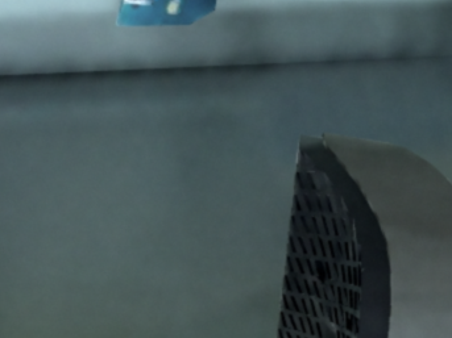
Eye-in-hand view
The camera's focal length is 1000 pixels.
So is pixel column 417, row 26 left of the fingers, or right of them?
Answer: right
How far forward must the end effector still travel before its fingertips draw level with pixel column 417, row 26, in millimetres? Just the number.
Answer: 71
